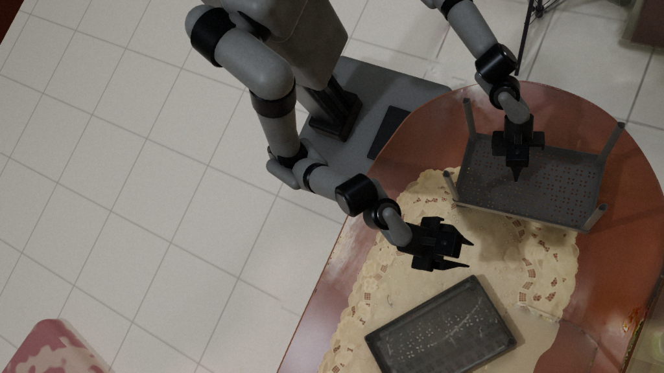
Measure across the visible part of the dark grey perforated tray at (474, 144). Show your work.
Physical span: about 28.9 cm
Edges: (461, 164), (598, 195)
Span in pixels = sqrt((598 - 461)^2 + (195 - 164)^2) = 140 px
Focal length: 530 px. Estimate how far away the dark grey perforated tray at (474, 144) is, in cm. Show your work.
Depth = focal length * physical span / span in pixels = 530 * 28.9 / 140 = 109.4 cm
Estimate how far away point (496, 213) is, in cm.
116.1
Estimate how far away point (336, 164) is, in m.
1.84
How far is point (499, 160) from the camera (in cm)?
118.3
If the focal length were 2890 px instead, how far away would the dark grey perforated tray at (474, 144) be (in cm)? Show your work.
Depth = focal length * physical span / span in pixels = 2890 * 28.9 / 140 = 596.6 cm
